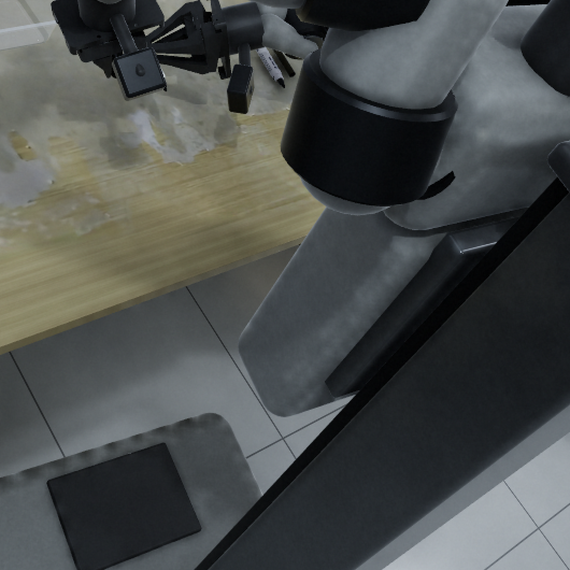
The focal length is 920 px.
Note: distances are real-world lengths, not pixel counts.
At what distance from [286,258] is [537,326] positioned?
1.49 metres

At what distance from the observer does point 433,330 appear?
0.71 metres

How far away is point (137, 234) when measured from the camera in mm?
1014

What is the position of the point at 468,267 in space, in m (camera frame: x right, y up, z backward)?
(0.132, 0.013, -0.669)

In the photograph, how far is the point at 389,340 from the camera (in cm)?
73.3

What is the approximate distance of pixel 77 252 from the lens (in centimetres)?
97.2

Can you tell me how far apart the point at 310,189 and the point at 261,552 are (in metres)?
0.54

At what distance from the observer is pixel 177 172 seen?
1.09 m

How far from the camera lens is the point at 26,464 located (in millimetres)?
1605

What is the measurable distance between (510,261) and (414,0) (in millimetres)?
217

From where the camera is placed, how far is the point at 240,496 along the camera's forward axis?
1.50m

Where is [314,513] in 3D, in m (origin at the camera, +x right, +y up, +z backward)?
(0.027, -0.211, -0.883)

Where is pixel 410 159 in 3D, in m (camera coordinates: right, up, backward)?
(0.072, 0.072, -0.523)

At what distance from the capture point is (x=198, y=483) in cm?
148.8

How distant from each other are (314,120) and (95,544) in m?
1.01

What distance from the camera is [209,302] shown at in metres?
1.94
